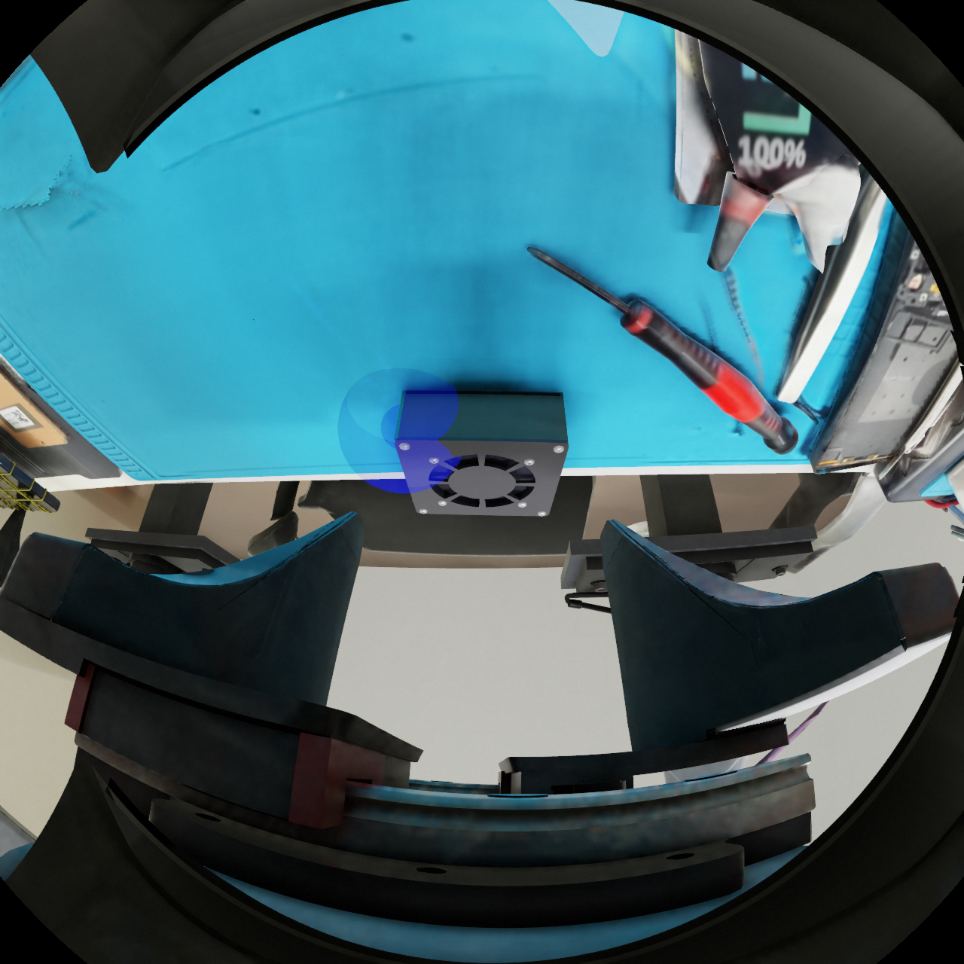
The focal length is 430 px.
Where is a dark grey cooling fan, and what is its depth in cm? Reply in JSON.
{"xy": [462, 466], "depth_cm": 16.7}
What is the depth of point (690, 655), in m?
0.079
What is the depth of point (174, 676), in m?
0.028
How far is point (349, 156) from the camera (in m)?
0.083
